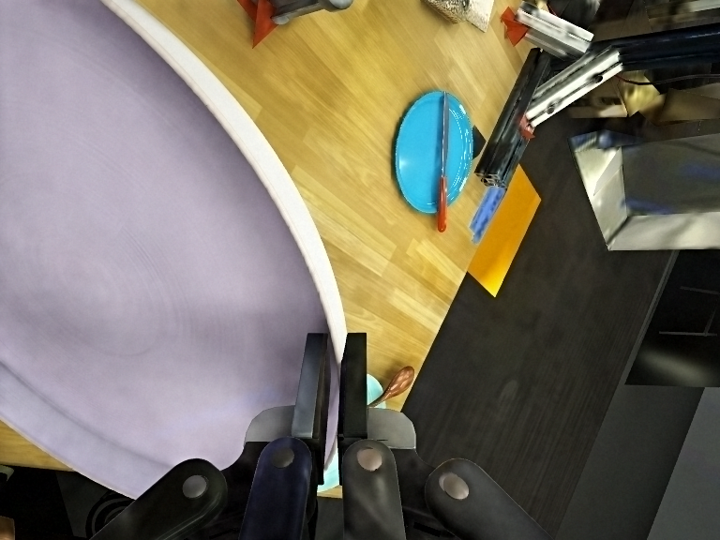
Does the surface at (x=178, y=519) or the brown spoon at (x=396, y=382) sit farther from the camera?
the brown spoon at (x=396, y=382)

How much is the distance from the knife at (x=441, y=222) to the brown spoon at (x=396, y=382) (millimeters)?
259 millimeters

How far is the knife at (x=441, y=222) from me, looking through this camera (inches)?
27.3 inches

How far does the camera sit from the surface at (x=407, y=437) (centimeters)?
10.9 centimeters

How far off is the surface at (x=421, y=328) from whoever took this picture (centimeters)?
75.7 centimeters

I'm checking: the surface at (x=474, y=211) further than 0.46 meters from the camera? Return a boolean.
true

